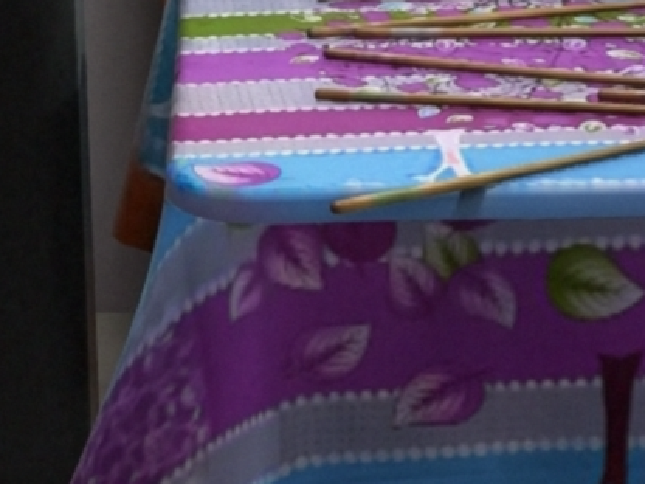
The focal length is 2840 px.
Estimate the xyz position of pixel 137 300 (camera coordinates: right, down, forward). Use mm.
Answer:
(-207, 65, 3167)

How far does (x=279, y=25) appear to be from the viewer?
1.752 m

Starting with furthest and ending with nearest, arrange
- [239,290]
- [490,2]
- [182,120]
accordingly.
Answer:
[490,2], [182,120], [239,290]

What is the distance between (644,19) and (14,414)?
0.470 m

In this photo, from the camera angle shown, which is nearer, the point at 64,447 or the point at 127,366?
the point at 127,366

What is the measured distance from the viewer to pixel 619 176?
4.869ft

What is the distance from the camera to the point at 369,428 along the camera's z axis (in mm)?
1513

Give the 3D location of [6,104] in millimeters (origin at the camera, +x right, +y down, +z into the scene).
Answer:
(-193, -84, 1736)

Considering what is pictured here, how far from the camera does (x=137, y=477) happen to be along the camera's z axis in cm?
147.3

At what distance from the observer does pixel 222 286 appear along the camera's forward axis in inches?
58.11

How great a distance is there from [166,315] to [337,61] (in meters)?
0.264

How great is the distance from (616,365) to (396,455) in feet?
0.416

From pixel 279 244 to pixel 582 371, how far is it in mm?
176

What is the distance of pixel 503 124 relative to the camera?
1566mm

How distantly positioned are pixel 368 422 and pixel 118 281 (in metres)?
1.667

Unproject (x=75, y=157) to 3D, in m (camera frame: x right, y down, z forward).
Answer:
(-0.154, -0.053, 1.767)

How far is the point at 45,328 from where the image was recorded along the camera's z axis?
178.9 centimetres

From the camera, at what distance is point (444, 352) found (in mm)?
1499

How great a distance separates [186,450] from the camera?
1.477m

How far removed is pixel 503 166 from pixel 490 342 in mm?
93

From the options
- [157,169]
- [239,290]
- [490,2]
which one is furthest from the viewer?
[157,169]

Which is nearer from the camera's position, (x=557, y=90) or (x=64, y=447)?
(x=557, y=90)
